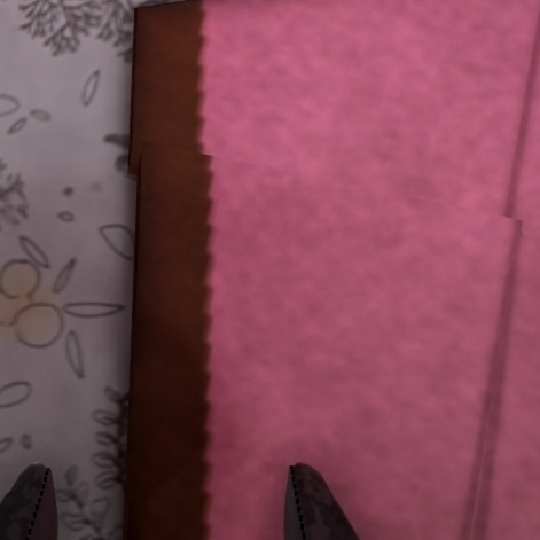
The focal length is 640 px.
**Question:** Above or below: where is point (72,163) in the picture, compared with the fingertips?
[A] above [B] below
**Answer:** A

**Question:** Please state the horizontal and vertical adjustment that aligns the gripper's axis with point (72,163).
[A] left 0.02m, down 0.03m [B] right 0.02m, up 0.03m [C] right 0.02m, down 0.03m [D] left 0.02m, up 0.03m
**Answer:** D

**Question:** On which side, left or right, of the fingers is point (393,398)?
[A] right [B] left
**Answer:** A

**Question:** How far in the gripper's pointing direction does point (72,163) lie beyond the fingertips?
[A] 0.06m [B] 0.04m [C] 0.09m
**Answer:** A

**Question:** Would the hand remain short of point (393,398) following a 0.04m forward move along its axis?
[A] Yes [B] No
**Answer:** B

